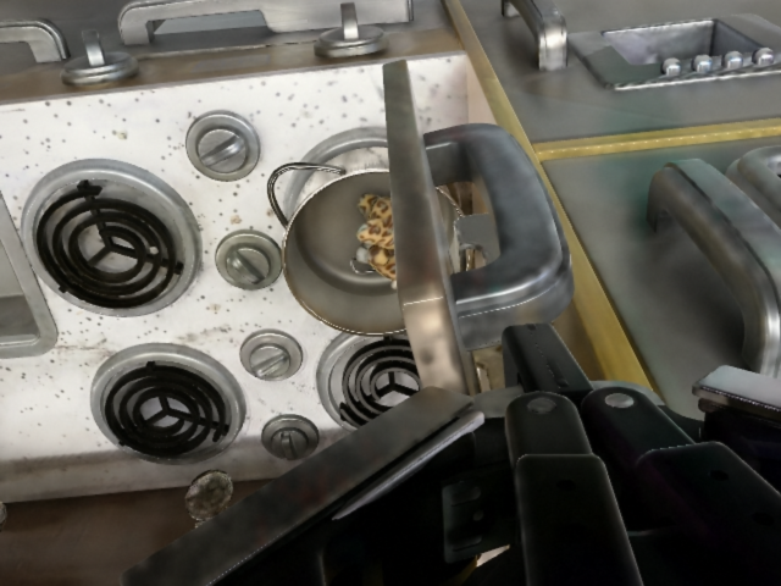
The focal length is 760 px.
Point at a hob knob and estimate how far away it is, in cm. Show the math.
Pixel: (264, 360)
Edges: (248, 360), (290, 360)
Size in the image = 290 - 248 = 42 px
True size ~ 3.5 cm
Distance from the camera = focal length * true size / size in the image = 760 * 3.5 / 42 = 63.3 cm
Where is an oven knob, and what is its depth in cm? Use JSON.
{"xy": [77, 66], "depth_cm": 55.2}
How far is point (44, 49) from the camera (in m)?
0.635
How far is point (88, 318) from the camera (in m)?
0.626
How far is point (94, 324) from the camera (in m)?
0.629
